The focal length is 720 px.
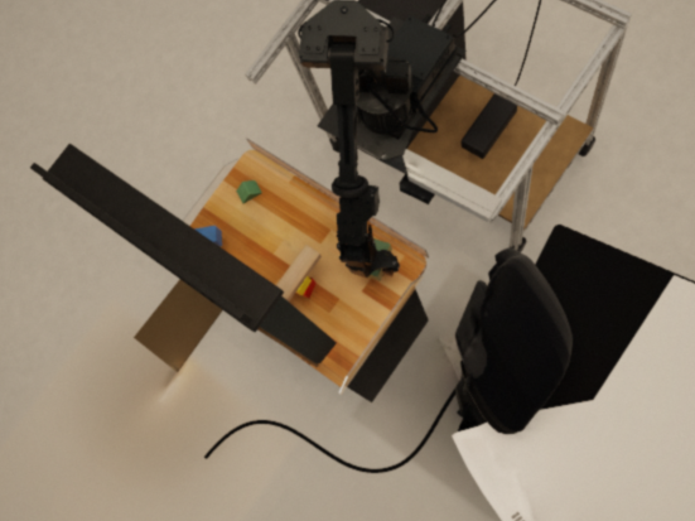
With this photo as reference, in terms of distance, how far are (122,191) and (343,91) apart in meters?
0.30

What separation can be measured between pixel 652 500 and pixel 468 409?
29.7 centimetres

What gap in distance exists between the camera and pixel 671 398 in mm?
1097

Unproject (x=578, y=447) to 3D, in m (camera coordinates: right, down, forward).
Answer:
(0.354, 0.286, 1.102)

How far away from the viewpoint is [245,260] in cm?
124.2

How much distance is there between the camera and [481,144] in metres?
1.58

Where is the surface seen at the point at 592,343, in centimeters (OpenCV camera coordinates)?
(38.9, 13.2, 114.5)

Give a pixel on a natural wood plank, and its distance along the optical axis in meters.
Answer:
[300, 263], 1.143 meters

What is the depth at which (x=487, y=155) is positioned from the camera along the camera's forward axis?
5.271 ft

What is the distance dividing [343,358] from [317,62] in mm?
497

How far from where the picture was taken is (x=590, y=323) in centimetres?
115.4

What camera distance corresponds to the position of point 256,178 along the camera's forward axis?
1283 mm

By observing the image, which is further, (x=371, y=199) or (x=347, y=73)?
(x=371, y=199)

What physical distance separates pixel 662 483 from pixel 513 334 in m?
0.33

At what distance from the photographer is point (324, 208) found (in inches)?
48.91

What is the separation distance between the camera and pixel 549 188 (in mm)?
1559

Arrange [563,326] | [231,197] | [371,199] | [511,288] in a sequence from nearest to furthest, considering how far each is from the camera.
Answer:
1. [371,199]
2. [511,288]
3. [563,326]
4. [231,197]

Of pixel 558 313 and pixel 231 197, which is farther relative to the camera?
pixel 231 197
